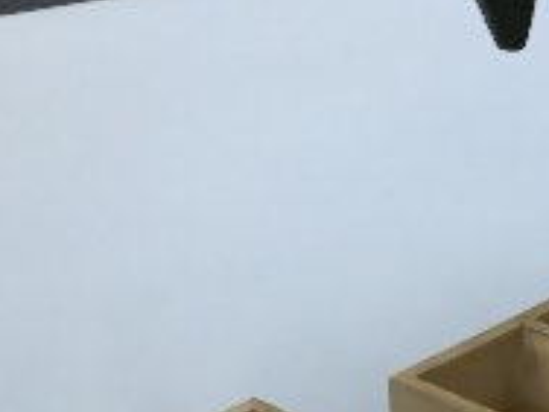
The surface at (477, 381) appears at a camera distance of 36.1 inches.
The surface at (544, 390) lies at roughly 36.6 inches from the camera.
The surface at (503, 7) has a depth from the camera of 36.9 inches.
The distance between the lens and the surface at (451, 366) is 35.5 inches.
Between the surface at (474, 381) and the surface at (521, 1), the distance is 6.2 inches.
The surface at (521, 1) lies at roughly 37.2 inches from the camera.
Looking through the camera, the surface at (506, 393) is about 36.6 inches away.
